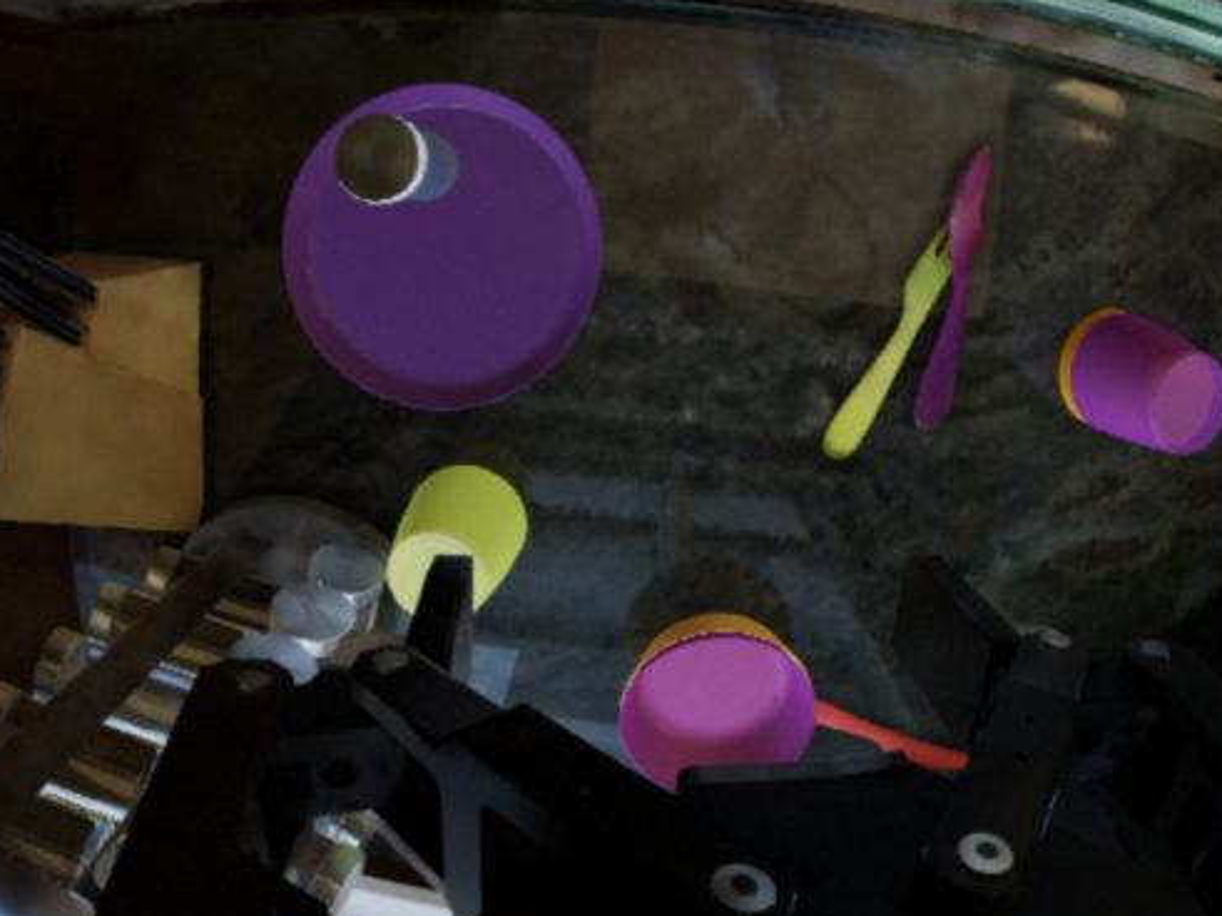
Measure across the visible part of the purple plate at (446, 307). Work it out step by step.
Real span ≈ 18.8 cm
Edges: (328, 132), (557, 360)
Apparent span = √((557 - 328)² + (360 - 132)²) = 323 px
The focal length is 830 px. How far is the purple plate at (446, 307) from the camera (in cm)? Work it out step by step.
Depth = focal length · real span / apparent span = 830 · 18.8 / 323 = 48.3 cm
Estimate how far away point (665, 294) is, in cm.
46.6
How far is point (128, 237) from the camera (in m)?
0.50
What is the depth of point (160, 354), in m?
0.46
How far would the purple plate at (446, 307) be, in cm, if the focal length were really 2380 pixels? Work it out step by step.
Depth = focal length · real span / apparent span = 2380 · 18.8 / 323 = 138.5 cm
